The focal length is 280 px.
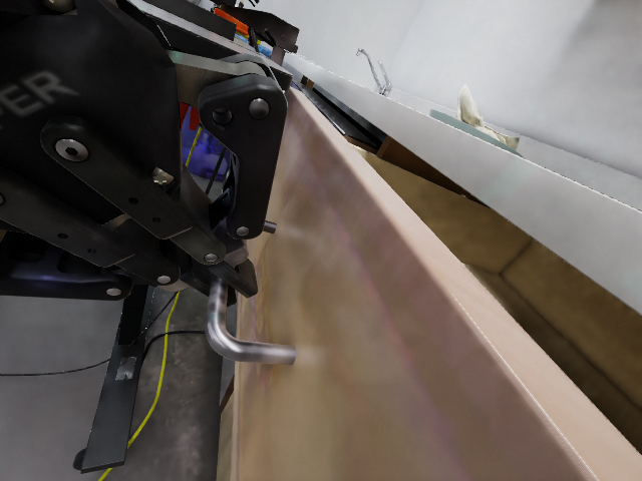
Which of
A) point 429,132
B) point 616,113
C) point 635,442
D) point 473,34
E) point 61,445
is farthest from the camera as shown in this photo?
point 473,34

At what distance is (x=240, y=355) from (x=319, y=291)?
39mm

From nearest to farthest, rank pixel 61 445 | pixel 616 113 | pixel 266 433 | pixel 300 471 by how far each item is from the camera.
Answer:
pixel 300 471 < pixel 266 433 < pixel 61 445 < pixel 616 113

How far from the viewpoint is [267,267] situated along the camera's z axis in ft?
0.635

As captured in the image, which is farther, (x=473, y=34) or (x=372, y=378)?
(x=473, y=34)

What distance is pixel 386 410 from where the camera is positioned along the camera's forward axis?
2.62 inches

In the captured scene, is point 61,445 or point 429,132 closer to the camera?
point 429,132

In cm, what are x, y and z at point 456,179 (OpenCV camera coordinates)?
(9.3, -4.1, 19.1)

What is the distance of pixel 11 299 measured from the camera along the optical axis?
780 millimetres

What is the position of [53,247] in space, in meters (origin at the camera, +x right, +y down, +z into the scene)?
(-0.102, 0.002, 0.107)

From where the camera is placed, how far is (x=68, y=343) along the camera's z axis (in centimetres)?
75.6

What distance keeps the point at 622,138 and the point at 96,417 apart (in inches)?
50.19

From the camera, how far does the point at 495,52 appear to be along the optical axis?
39.09 inches

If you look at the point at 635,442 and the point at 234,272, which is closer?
the point at 234,272

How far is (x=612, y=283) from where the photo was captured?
0.110m

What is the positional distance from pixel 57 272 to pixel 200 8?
0.357 m

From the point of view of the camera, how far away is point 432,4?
4.653ft

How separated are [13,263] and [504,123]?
3.667 ft

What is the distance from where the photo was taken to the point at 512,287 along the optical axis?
496mm

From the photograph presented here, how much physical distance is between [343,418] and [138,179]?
89mm

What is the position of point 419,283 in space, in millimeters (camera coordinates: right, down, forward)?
(24, 10, 67)

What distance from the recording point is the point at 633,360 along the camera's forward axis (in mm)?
348

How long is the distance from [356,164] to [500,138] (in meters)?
0.721
